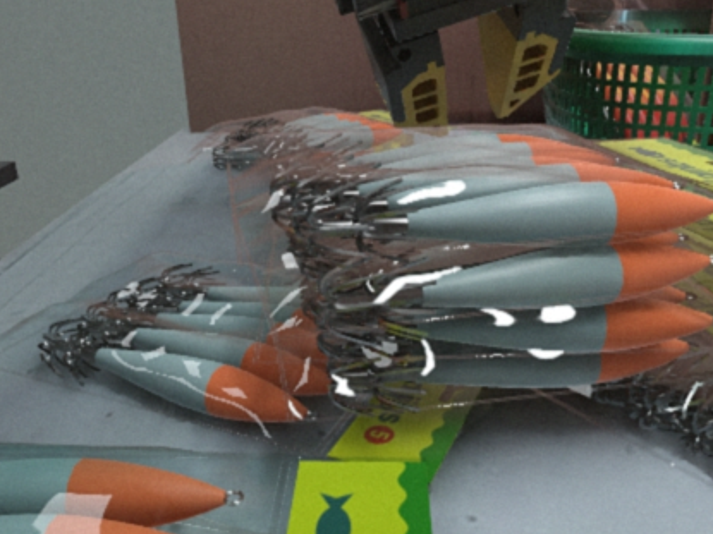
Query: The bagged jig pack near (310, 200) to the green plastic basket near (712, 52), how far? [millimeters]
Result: Estimated: 258 millimetres.
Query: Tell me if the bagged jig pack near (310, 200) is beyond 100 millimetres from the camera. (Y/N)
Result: Y
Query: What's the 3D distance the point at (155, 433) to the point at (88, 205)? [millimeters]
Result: Approximately 269 millimetres.
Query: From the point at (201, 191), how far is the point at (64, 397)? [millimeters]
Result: Straight line: 252 millimetres.
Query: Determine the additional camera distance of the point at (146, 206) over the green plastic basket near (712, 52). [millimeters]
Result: by 107 millimetres
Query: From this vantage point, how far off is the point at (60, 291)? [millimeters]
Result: Maybe 317 millimetres.
